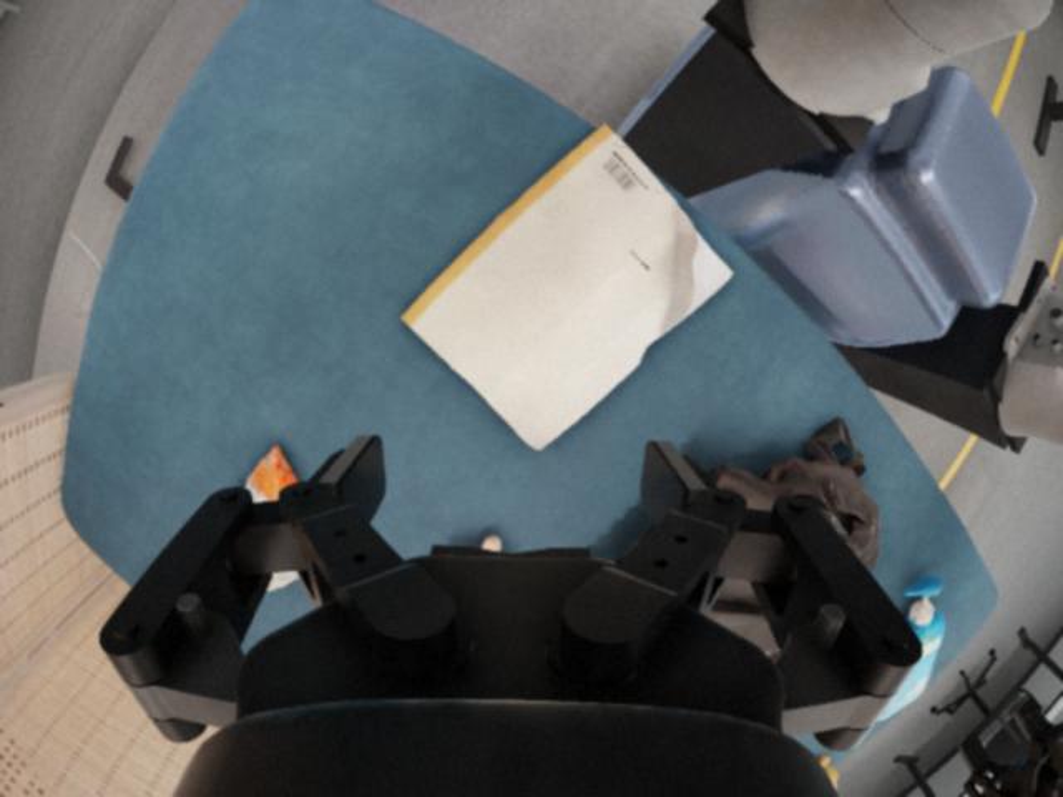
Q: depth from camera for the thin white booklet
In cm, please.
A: 33.7 cm
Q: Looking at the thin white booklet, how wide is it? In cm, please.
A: 14.8 cm
